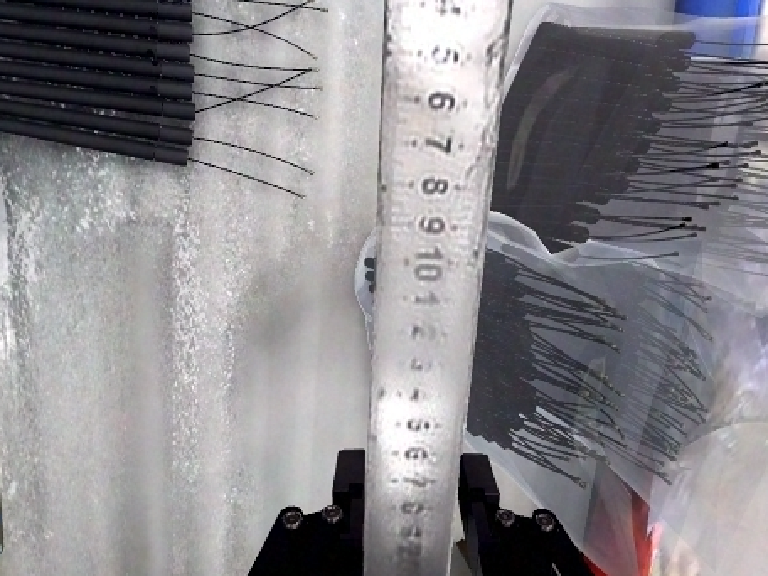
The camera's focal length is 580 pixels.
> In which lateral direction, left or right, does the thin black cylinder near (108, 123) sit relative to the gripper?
left
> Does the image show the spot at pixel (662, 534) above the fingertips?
no
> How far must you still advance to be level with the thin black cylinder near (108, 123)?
17.8 centimetres
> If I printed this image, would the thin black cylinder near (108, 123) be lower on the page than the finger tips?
no
